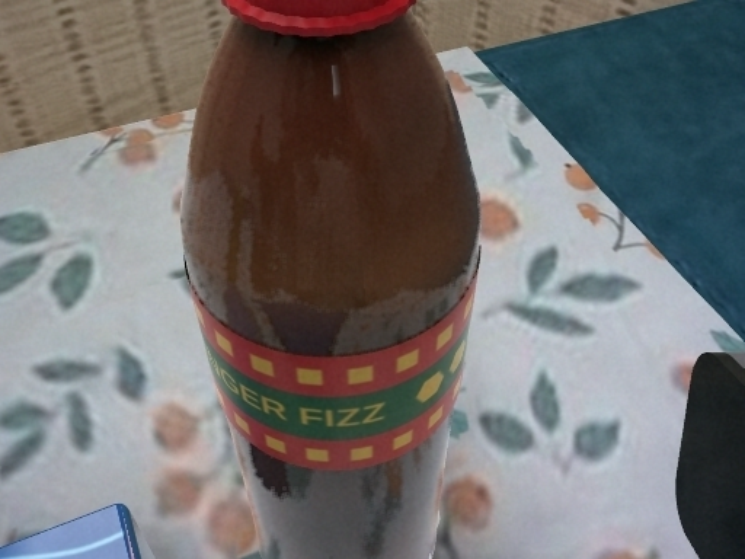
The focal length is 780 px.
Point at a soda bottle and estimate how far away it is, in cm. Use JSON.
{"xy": [291, 195], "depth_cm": 13.0}
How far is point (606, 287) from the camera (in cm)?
38.3
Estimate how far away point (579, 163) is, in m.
0.448
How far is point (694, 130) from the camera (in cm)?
46.8
